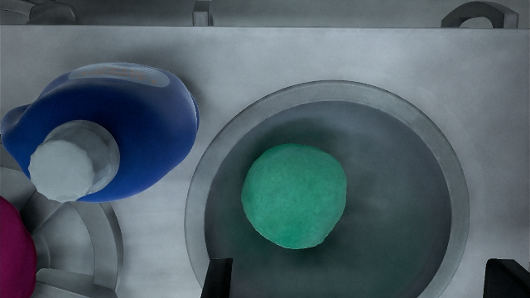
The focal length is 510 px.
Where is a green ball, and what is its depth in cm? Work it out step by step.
Location: (291, 200)
Endpoints: (270, 241), (317, 148)
Apparent span = √((317 − 270)² + (241 − 148)²) = 104 px
Actual span ≈ 6.4 cm
Distance from the camera = focal length × actual span / apparent span = 510 × 6.4 / 104 = 31.4 cm
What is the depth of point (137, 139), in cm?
17.6
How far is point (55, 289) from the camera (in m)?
0.264
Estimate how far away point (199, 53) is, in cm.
26.8
